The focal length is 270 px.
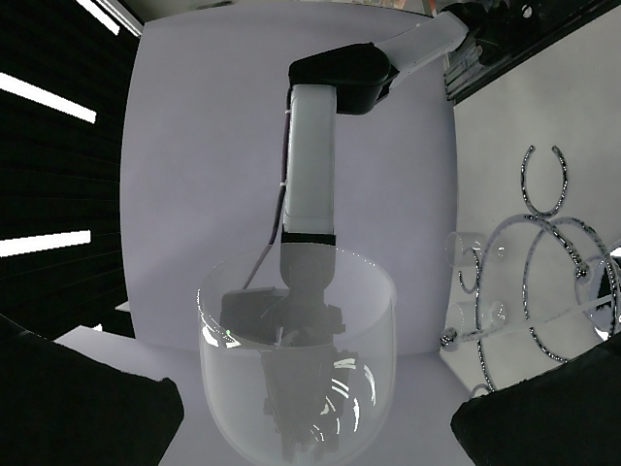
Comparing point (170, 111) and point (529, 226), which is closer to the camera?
point (529, 226)

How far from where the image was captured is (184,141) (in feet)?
2.098

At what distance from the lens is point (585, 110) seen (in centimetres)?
20.9

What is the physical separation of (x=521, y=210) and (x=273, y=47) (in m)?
0.715

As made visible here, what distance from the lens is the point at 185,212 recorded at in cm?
66.1

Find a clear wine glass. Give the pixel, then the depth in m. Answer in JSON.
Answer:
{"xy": [309, 405], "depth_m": 0.058}

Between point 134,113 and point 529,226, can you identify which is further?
point 134,113

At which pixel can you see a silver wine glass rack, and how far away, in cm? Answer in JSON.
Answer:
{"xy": [599, 292], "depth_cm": 19.4}

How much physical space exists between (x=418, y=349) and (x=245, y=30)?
106.6cm

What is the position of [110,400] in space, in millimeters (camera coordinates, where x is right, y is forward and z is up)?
(-42, 38, -35)

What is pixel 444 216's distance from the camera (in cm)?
67.9

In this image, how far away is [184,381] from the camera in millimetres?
555

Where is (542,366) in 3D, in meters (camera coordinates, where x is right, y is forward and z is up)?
(0.385, 0.290, -0.221)

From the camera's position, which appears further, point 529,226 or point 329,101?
point 529,226

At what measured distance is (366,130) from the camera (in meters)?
0.650

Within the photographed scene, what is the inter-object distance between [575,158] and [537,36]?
228 mm

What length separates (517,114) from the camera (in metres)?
0.368

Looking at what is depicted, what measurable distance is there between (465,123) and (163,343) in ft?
3.459

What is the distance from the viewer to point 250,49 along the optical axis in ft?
2.017
